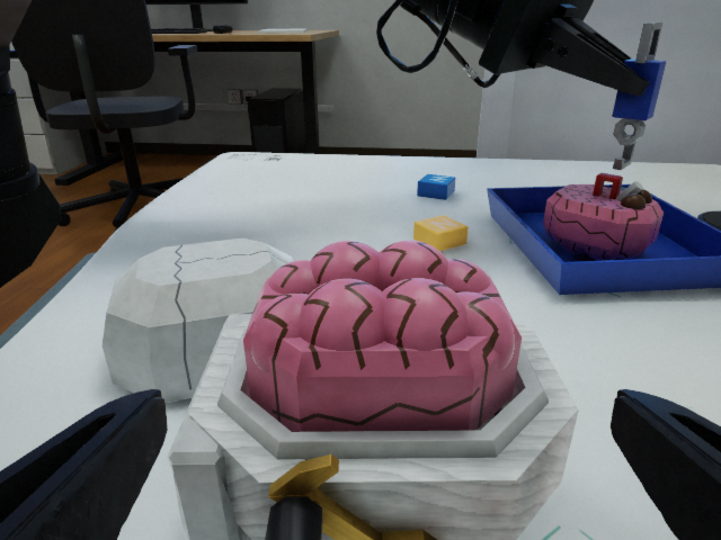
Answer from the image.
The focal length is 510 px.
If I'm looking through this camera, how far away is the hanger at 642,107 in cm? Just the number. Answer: 33.2
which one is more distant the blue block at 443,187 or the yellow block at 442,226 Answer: blue block
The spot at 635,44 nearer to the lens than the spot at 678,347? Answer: No
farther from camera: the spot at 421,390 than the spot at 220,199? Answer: No
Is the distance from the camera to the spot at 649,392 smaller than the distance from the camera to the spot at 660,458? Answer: No
